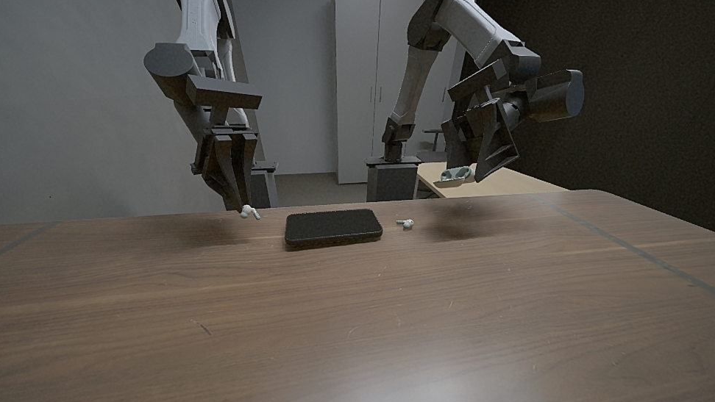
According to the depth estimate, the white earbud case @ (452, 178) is 0.390 meters from the camera.
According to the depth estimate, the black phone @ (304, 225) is 0.394 meters from the camera.
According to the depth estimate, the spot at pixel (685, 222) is 0.477 meters from the camera.
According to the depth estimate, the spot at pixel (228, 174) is 0.334 meters from the camera.
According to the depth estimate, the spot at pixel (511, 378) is 0.211 meters from the camera.
